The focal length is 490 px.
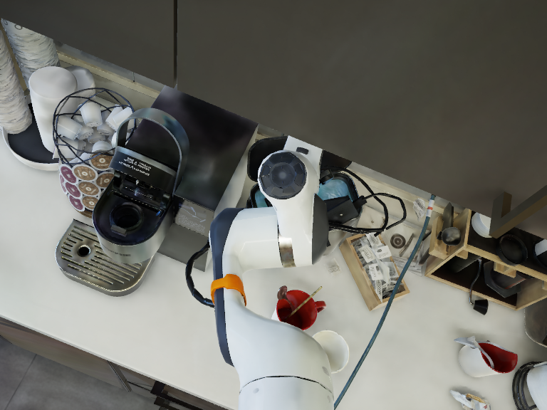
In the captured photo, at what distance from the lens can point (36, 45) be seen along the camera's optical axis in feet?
3.41

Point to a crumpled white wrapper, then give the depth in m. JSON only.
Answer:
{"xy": [471, 403], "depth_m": 1.088}

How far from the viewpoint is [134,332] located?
1071 millimetres

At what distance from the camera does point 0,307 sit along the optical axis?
1046 millimetres

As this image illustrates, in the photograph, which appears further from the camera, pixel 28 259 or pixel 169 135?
pixel 28 259

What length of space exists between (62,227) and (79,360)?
1.503 ft

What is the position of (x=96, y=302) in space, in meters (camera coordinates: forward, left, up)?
(1.086, 0.393, -0.216)

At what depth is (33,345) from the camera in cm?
148.2

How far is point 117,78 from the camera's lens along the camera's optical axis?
1.26 metres

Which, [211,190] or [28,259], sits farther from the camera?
[28,259]

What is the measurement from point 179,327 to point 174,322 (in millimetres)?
14

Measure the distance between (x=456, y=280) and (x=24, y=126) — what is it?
3.806 feet

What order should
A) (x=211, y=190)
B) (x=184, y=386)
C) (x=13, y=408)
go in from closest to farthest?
(x=211, y=190) < (x=184, y=386) < (x=13, y=408)

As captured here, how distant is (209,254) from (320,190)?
0.29 metres

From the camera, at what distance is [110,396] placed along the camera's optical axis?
1.78m

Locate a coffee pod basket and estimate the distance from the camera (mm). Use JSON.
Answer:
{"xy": [87, 126], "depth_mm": 1063}

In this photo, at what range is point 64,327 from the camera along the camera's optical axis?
105.1 centimetres

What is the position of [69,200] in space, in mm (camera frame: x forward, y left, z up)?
(1134, 473, 11)

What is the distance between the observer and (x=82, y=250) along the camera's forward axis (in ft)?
3.59

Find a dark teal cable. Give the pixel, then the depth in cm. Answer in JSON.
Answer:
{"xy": [431, 204], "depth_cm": 107.5}
